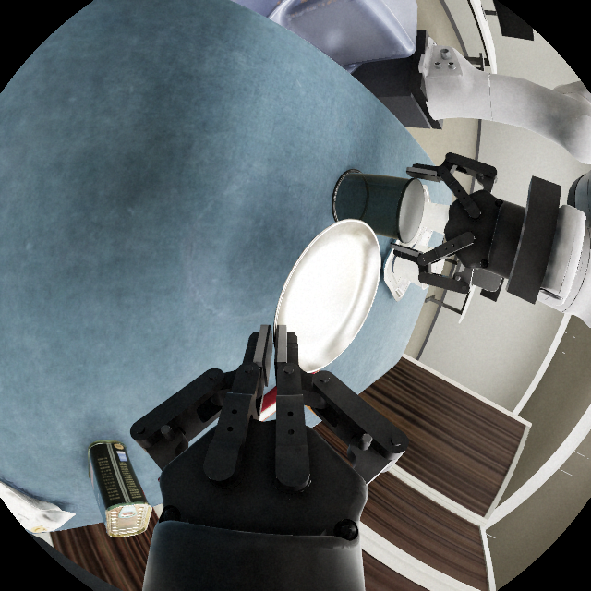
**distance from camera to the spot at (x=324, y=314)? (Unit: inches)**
8.7 in from the camera.

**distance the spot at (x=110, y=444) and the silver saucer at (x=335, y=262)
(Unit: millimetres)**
Approximately 320 mm.

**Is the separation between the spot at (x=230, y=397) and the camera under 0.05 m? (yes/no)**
No.

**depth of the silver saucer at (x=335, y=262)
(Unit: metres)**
I'd estimate 0.203 m.

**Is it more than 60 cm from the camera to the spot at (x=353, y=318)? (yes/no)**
No.

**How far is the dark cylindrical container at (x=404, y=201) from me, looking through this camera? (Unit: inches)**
Approximately 9.6 in.

